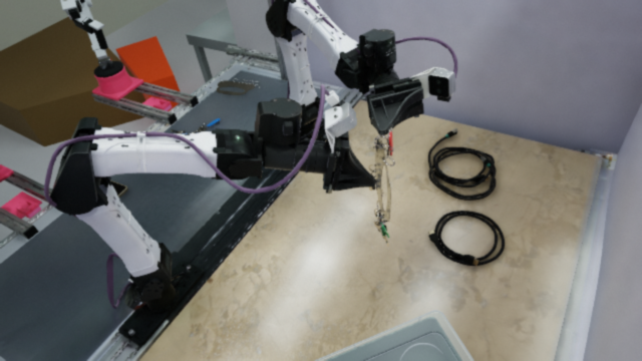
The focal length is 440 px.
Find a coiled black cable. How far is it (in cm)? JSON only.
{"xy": [436, 240], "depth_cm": 100.1}
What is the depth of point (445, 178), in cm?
114.2
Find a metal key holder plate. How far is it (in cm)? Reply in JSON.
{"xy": [380, 147], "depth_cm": 77.7}
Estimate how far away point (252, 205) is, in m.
1.152
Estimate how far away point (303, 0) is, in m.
0.962
